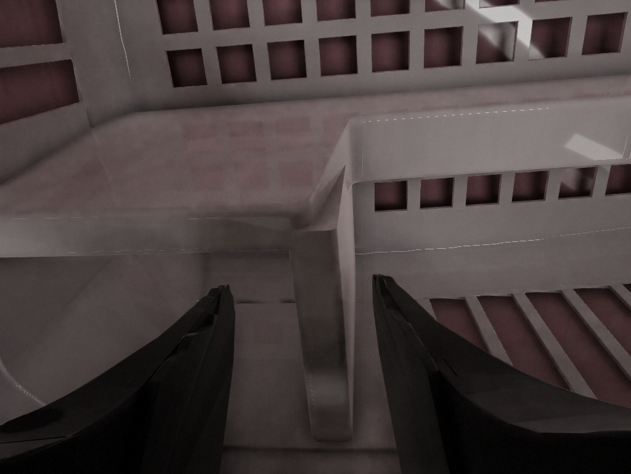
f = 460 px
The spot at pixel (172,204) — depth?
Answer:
10.9 cm
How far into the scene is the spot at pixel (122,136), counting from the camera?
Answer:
15.9 cm
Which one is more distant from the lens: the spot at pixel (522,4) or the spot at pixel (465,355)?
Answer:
the spot at pixel (522,4)
